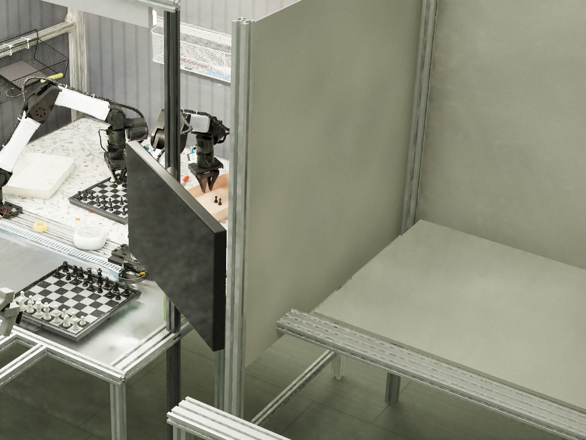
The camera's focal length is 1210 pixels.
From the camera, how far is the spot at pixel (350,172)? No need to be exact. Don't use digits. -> Three hundred sixty centimetres.
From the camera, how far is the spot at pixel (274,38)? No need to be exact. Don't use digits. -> Two hundred ninety-nine centimetres.
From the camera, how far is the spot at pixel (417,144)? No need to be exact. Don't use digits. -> Three hundred ninety-one centimetres.
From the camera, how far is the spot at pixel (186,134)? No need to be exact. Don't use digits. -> Three hundred seventy centimetres.
